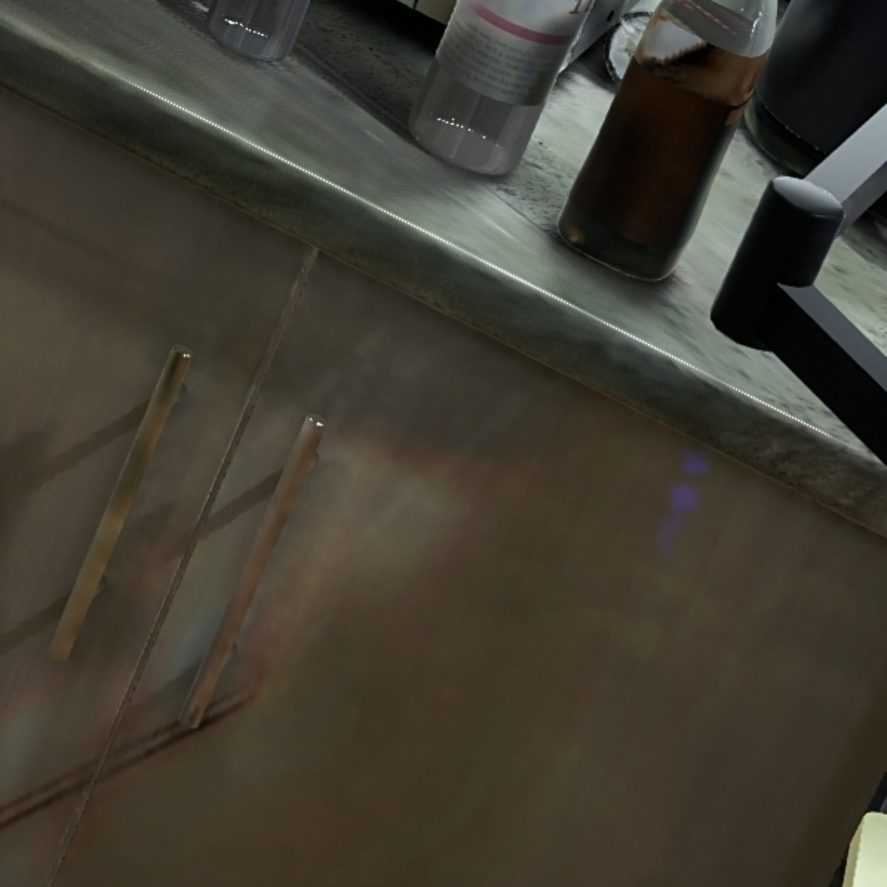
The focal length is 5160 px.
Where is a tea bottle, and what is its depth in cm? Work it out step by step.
Pixel: (653, 192)
Endpoints: (622, 78), (735, 130)
Span in pixels = sqrt((735 - 622)^2 + (130 - 78)^2) = 124 px
True span ≈ 6.7 cm
Distance from the camera = focal length * true span / span in pixels = 5160 * 6.7 / 124 = 278.8 cm
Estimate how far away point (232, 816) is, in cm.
290.4
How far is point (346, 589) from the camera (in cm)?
284.3
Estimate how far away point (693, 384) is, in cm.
272.2
